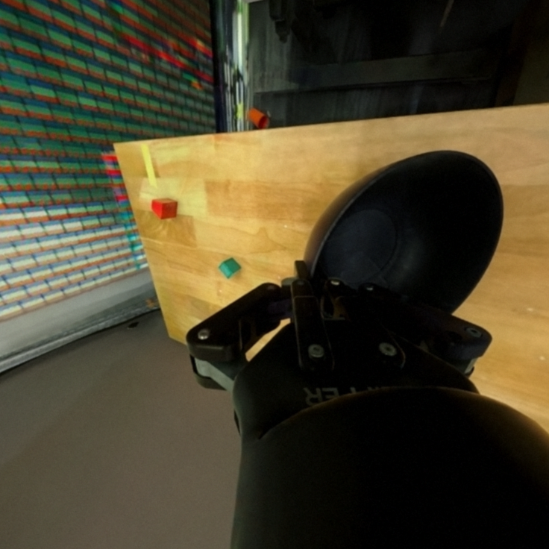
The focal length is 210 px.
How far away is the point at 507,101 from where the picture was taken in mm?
583

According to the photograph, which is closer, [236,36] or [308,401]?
[308,401]

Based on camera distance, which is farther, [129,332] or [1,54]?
[129,332]

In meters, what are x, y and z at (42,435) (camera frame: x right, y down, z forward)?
(-0.522, 0.363, 0.466)

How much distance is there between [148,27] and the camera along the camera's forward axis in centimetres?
65.0

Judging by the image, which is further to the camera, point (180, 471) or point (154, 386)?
point (154, 386)

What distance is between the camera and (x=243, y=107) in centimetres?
98.2

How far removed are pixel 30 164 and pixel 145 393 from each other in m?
0.666

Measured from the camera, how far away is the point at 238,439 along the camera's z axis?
0.483 m

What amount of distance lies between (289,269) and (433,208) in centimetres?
24.6

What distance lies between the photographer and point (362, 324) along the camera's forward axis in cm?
8.4

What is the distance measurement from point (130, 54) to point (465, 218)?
3.215ft

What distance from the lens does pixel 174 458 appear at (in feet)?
1.463

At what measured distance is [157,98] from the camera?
2.377 ft

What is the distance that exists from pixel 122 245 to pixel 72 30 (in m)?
0.567

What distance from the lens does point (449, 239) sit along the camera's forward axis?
202 mm

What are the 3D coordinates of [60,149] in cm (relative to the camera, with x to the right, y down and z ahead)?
(-58.2, -34.2, 56.4)

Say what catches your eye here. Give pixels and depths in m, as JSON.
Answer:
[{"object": "red block", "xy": [168, 207], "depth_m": 0.458}]
